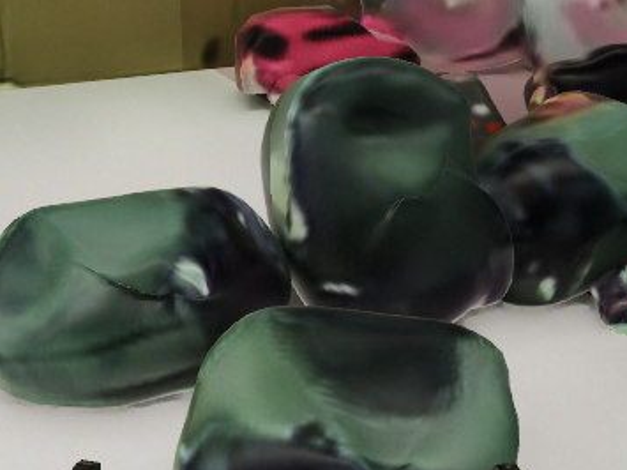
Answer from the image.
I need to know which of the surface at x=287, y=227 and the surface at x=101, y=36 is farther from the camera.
surface at x=101, y=36
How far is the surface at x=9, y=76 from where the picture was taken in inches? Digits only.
45.0
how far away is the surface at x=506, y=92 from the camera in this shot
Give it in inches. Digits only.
46.7
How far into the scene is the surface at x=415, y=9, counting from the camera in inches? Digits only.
47.7
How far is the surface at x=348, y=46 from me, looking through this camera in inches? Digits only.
42.0
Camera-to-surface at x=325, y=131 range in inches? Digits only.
21.3
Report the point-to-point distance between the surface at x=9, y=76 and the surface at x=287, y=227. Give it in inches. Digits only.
29.2
